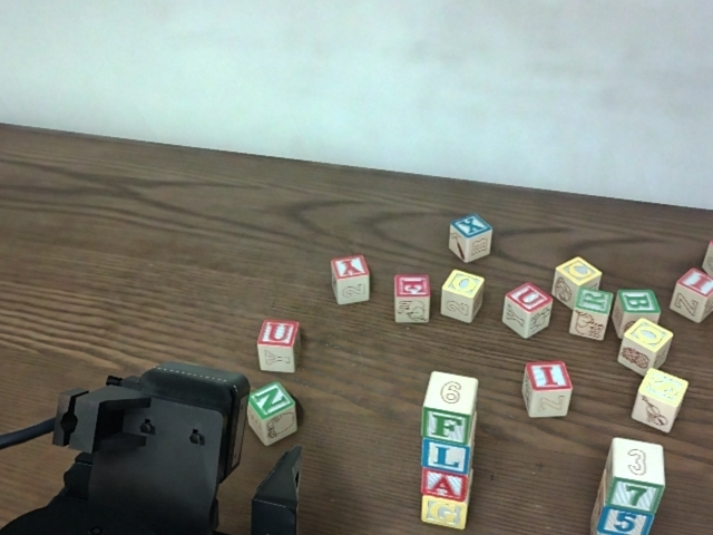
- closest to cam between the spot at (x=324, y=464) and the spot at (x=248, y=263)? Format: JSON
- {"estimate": "spot at (x=324, y=464)"}
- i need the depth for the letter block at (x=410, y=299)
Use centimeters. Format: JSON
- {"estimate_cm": 71.0}
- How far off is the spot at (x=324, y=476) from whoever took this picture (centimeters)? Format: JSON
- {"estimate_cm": 60.2}
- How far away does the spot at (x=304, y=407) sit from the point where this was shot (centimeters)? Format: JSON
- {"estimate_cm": 65.4}
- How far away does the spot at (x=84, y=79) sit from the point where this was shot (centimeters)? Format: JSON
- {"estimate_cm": 95.1}
